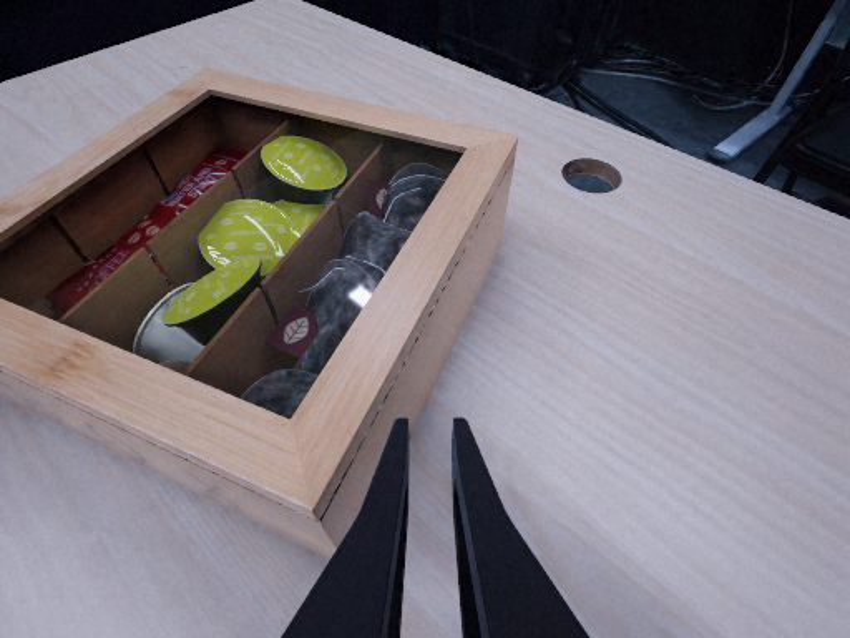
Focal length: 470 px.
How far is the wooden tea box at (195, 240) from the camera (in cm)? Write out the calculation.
True size ≈ 23.7 cm
Opposite edges: (46, 170), (447, 358)
Size in pixels = √((447 − 46)² + (358 − 170)²) = 443 px
Depth = focal length × true size ÷ size in pixels = 470 × 23.7 ÷ 443 = 25.1 cm
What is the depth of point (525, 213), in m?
0.364
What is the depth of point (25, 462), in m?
0.243
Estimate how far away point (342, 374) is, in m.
0.174
